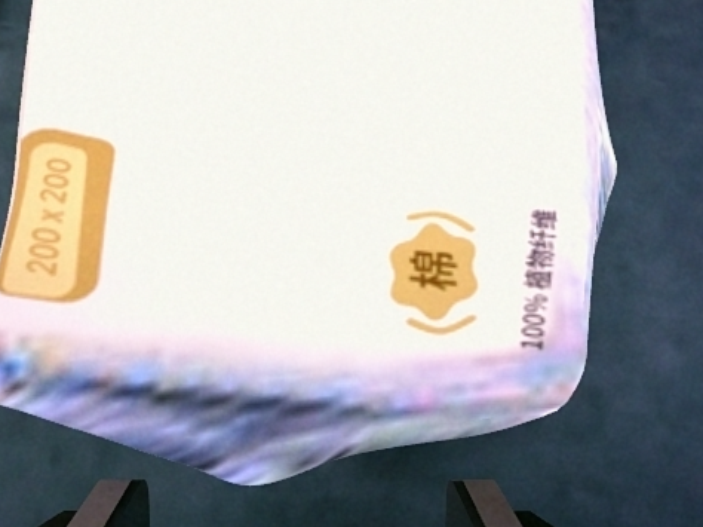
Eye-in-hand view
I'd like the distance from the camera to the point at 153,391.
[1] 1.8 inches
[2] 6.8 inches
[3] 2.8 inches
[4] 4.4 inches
[4]
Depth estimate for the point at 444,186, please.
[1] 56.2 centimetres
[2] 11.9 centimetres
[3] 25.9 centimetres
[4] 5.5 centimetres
[2]
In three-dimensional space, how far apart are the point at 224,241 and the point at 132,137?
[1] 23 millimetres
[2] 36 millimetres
[1]
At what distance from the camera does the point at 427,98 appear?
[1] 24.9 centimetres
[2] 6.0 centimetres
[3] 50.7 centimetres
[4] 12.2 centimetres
[4]
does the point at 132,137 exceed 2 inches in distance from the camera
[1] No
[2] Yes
[2]
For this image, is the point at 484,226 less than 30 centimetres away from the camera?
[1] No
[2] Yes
[2]
